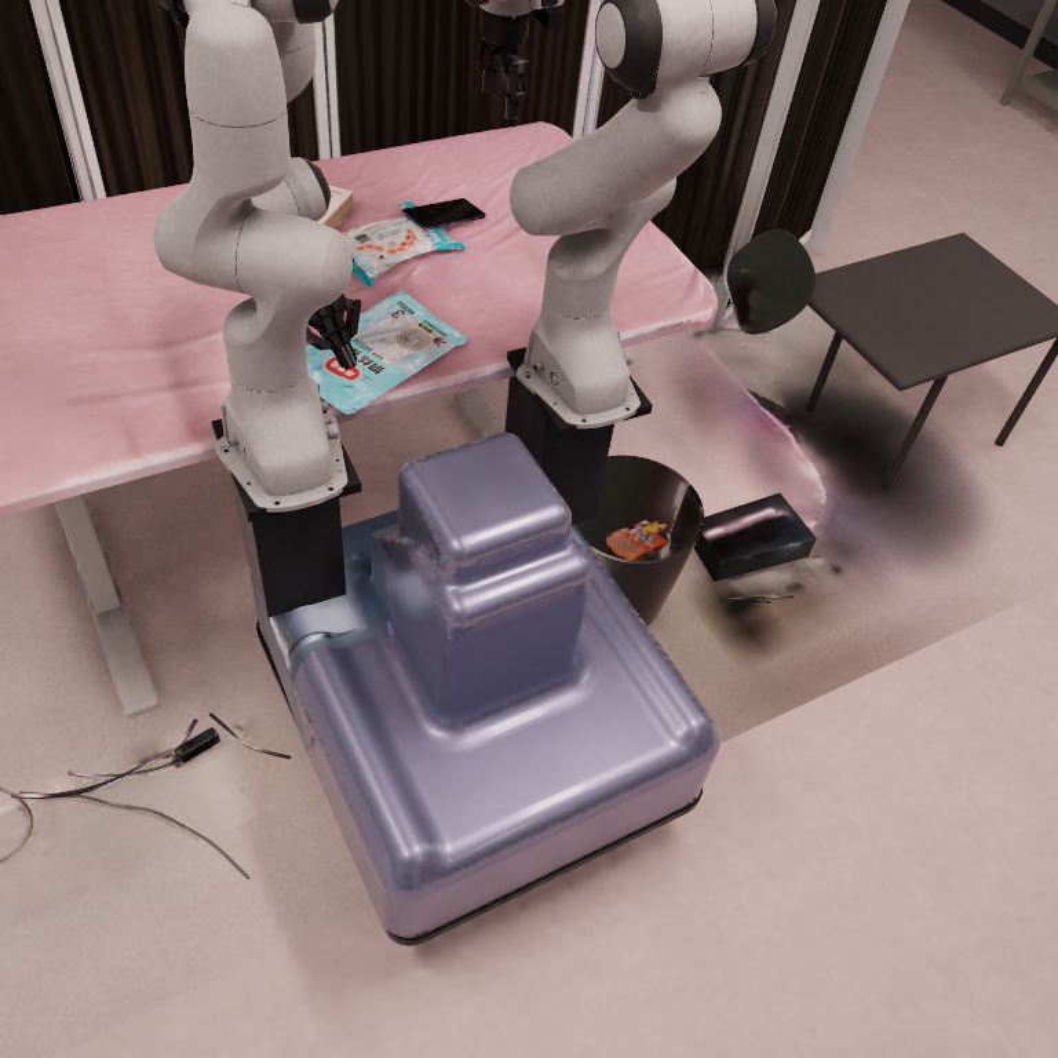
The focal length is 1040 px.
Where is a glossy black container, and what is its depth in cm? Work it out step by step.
Position in the image: (766, 525)
Edges: (698, 555), (803, 521)
Size in the image = √((803 - 698)² + (555 - 521)²) = 110 px
Real size ≈ 26.8 cm
Distance = focal length · real size / size in the image = 1040 · 26.8 / 110 = 253.4 cm
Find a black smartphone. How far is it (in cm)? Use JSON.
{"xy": [437, 212], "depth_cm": 200.9}
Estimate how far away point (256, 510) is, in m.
1.485
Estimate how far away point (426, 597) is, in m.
1.549
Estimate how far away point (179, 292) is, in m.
1.814
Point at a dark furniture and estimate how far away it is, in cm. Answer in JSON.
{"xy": [934, 336], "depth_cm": 243.7}
